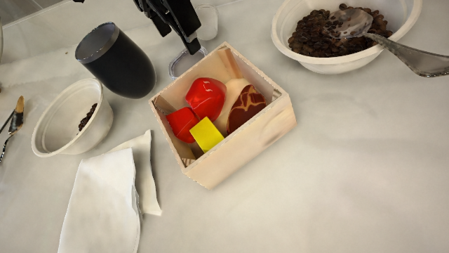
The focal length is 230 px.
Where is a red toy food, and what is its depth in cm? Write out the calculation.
Position in the image: (203, 93)
Edge pixels: (188, 91), (223, 105)
Apparent size = √((223 - 188)² + (105 - 91)²) = 38 px
Actual size ≈ 4.9 cm
Distance from the camera = focal length × actual size / apparent size = 230 × 4.9 / 38 = 29.7 cm
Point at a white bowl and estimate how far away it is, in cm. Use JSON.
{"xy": [65, 113], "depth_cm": 44.9}
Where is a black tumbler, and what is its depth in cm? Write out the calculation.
Position in the image: (126, 74)
Edge pixels: (100, 82), (136, 44)
Apparent size = √((136 - 100)² + (82 - 44)²) = 52 px
Actual size ≈ 8.3 cm
Distance from the camera = focal length × actual size / apparent size = 230 × 8.3 / 52 = 36.7 cm
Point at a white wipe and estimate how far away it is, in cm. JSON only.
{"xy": [114, 177], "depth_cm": 31.7}
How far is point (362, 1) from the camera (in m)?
0.302
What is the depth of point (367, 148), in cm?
23.6
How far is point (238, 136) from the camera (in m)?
0.236
